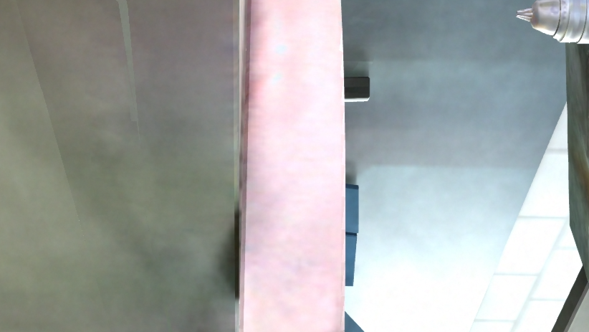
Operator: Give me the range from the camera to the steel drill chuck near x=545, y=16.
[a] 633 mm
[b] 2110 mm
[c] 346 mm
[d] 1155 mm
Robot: d
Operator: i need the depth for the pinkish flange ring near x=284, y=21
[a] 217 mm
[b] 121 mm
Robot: a
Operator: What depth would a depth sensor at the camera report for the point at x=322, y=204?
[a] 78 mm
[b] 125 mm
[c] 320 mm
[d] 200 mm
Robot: d
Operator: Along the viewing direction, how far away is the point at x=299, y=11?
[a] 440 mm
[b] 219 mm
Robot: b
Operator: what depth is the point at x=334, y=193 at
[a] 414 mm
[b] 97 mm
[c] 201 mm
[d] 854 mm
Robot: c
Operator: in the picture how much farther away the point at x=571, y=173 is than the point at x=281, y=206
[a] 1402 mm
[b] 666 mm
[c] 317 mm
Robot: a
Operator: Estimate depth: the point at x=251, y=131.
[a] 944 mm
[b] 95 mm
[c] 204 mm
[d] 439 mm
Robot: c
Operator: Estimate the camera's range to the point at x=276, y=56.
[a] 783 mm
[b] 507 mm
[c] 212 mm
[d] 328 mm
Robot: c
